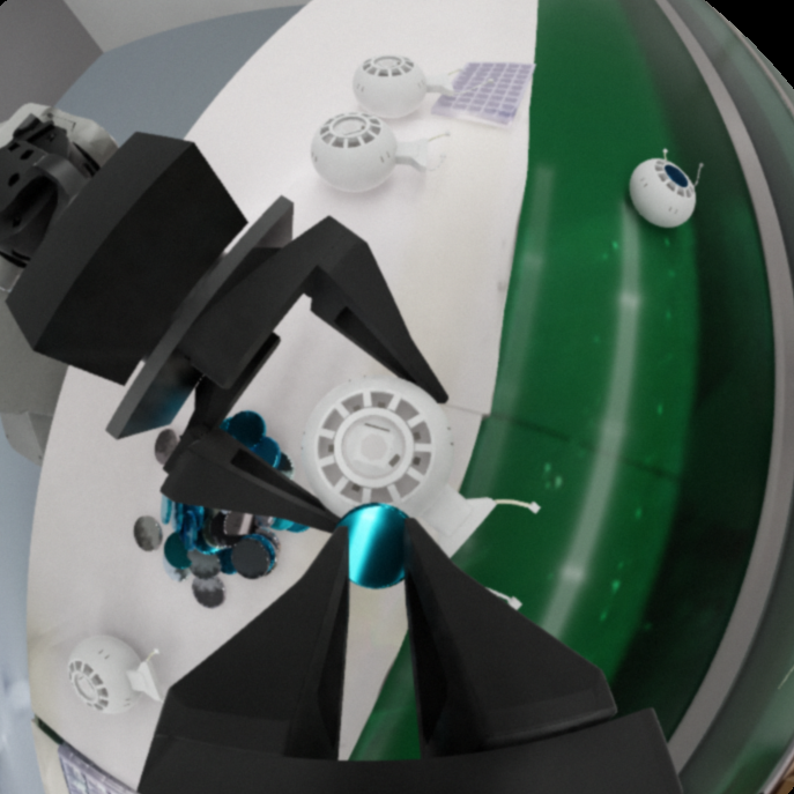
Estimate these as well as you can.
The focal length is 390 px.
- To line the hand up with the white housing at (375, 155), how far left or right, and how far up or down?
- 0.1 inches to the right, then 5.8 inches up
